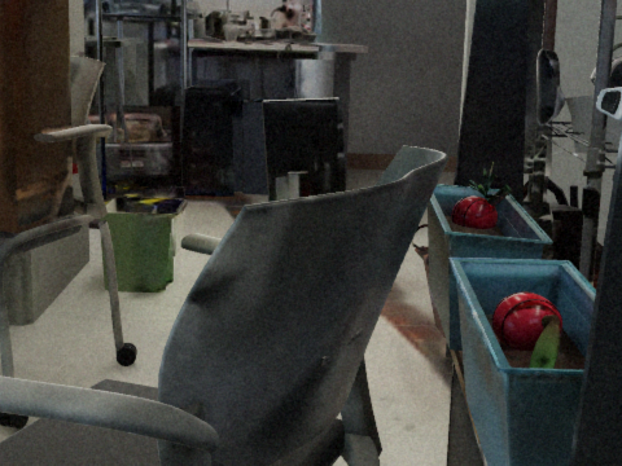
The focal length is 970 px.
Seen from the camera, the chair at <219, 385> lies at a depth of 79.8 cm.
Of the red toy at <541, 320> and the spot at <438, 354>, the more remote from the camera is the spot at <438, 354>.
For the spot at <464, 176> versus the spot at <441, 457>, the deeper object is the spot at <441, 457>.
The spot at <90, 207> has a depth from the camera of 244.6 cm.
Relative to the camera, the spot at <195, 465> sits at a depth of 77.9 cm.
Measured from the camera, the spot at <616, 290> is 50.2 cm away.
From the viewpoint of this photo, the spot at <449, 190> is 114.4 cm away.
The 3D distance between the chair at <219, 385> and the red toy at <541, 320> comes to 26.6 cm.
